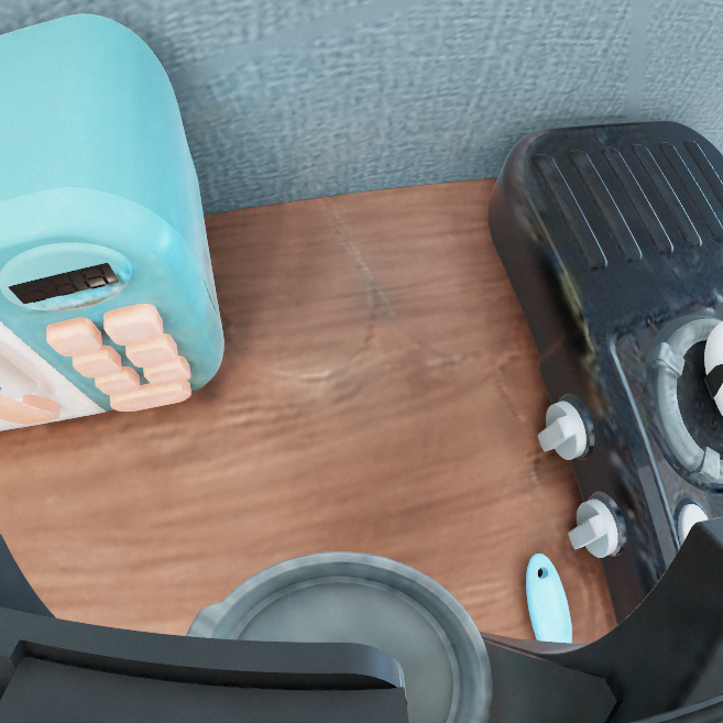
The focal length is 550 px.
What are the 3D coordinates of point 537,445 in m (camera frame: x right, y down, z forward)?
(0.086, 0.041, 0.259)

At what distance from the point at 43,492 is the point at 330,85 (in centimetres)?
23.7

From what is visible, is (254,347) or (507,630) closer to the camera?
(507,630)

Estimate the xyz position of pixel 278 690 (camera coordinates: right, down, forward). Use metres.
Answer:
(-0.005, 0.023, 0.034)

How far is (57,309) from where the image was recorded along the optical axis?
14.3 centimetres

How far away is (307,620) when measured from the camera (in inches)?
4.48

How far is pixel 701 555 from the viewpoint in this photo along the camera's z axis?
0.05 m

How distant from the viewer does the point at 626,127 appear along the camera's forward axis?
11.14 inches

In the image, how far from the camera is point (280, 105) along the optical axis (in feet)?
0.78

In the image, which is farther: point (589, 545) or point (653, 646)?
point (589, 545)

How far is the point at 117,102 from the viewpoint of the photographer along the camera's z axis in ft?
0.45

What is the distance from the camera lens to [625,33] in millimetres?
227

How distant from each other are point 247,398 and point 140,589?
0.10 metres

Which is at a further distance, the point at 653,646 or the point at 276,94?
the point at 276,94

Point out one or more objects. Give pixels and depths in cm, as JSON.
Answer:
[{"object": "spatula", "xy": [558, 625], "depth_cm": 22.1}]

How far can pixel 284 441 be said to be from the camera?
250mm

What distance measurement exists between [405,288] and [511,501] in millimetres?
119

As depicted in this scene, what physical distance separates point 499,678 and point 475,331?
194 millimetres
